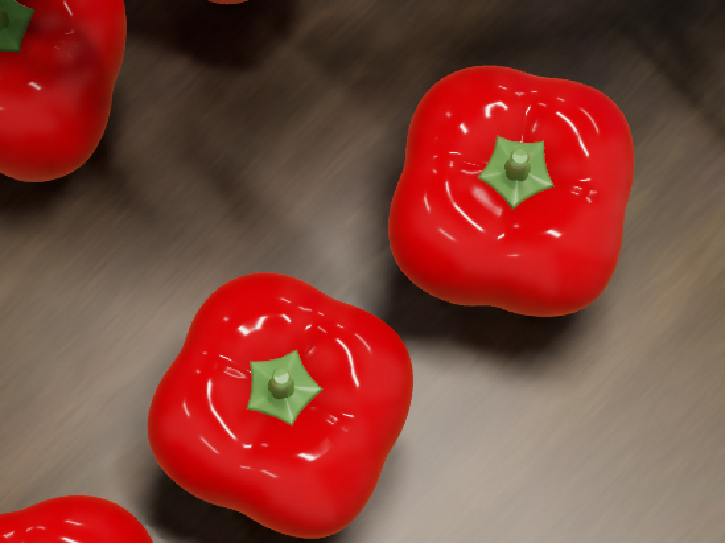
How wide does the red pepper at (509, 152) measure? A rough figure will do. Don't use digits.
Three inches.

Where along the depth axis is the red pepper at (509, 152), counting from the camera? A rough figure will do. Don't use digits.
Thirty-five inches.

